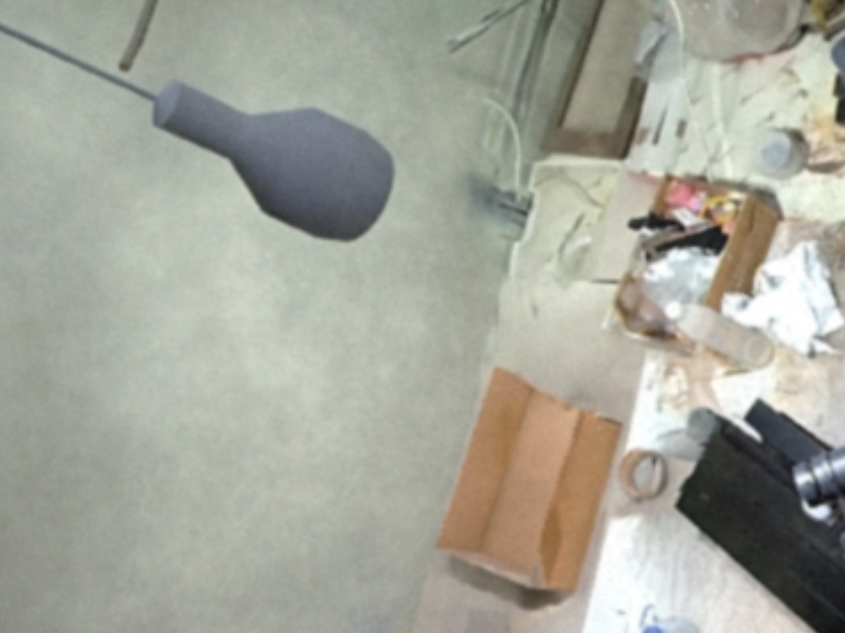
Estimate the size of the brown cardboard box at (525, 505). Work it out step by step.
Physical size ≈ 40.8 cm
Edge pixels: (503, 575), (561, 398)
Apparent size = √((561 − 503)² + (575 − 398)²) = 186 px
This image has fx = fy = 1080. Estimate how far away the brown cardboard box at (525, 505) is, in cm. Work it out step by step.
Distance from the camera = focal length × physical size / apparent size = 1080 × 40.8 / 186 = 236.9 cm
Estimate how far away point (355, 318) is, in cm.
242.2
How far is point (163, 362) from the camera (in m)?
2.12
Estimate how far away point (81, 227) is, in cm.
201.8
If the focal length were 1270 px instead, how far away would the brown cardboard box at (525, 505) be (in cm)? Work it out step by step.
Distance from the camera = focal length × physical size / apparent size = 1270 × 40.8 / 186 = 278.6 cm
